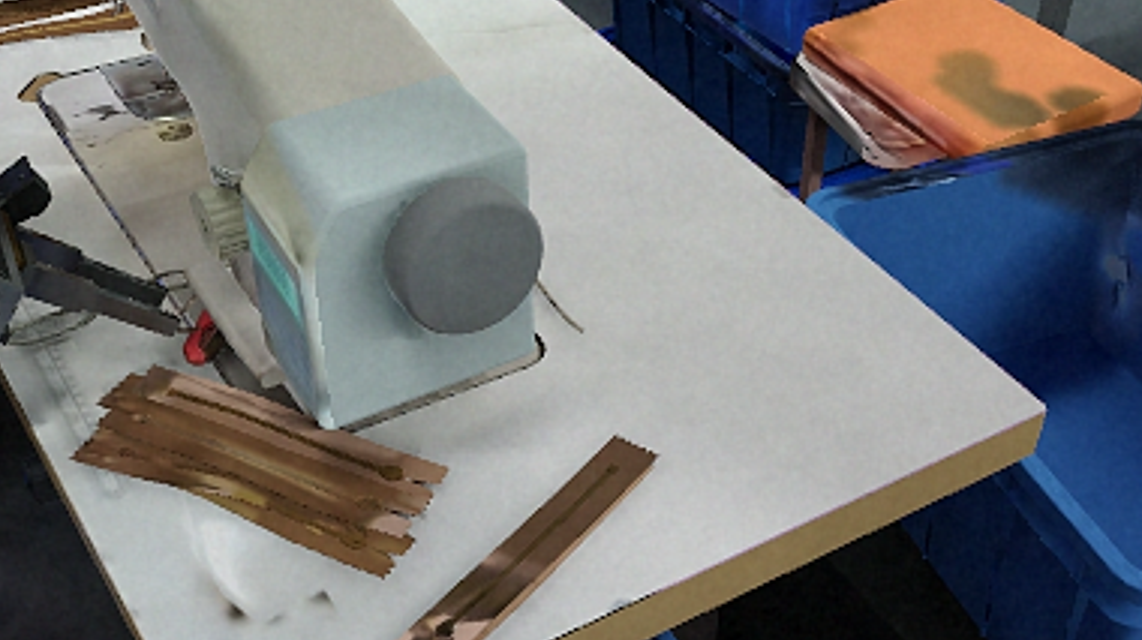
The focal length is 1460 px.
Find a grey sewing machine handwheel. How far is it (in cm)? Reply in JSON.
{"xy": [455, 247], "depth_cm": 68.9}
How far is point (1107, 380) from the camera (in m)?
1.629
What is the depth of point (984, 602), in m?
1.348
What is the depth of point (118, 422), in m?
0.851
